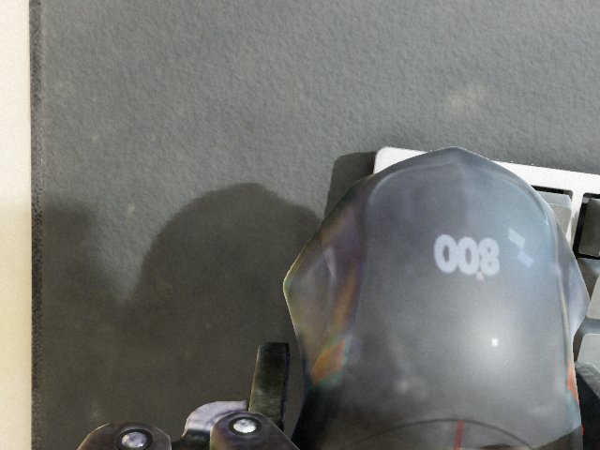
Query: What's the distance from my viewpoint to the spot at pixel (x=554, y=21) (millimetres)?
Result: The depth is 214 mm.
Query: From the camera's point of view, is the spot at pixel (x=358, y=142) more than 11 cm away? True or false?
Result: true
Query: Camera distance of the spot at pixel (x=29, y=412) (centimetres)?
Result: Close to 24.7 cm.
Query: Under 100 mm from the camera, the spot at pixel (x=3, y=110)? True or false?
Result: false
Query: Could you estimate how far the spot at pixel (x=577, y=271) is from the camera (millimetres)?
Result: The depth is 144 mm.
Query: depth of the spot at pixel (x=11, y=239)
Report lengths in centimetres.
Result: I'd say 23.3 cm.
